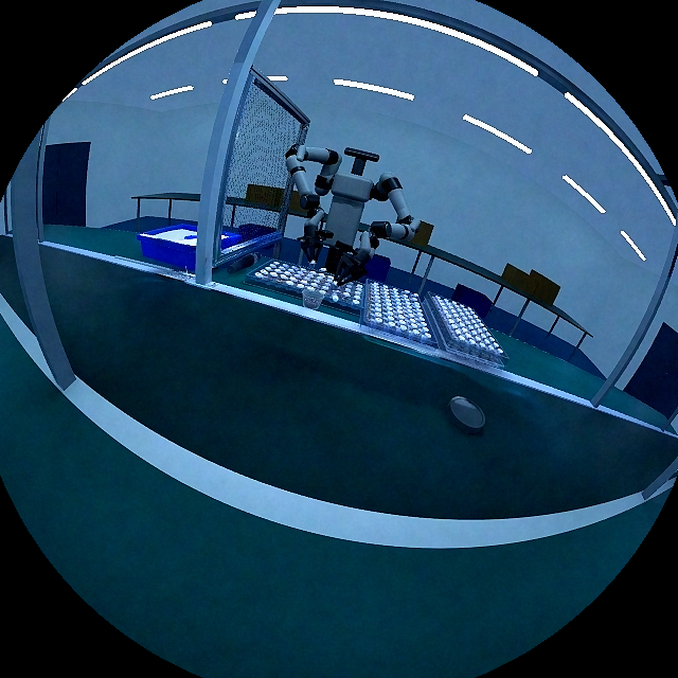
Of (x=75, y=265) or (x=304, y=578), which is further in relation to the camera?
(x=75, y=265)

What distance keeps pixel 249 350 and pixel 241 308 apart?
19.9 cm

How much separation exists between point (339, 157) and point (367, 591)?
149.9 centimetres

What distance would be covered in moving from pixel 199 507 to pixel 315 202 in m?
0.991

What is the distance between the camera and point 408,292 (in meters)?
1.062

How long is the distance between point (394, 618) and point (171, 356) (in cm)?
60.8

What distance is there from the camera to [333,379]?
0.545 metres

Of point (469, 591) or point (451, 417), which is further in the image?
point (451, 417)

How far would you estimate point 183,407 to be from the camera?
0.374 meters

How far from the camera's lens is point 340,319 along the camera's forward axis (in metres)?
0.776

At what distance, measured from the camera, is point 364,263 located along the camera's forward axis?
809 mm

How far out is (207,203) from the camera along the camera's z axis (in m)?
0.600

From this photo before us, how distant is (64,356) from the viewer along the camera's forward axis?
0.266 metres

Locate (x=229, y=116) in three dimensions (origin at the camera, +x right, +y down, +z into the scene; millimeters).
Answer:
(-311, -632, 465)

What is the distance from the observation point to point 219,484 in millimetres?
282

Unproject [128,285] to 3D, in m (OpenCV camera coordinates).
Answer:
(-0.724, -0.184, 0.641)

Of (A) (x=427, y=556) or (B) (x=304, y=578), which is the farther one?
(A) (x=427, y=556)
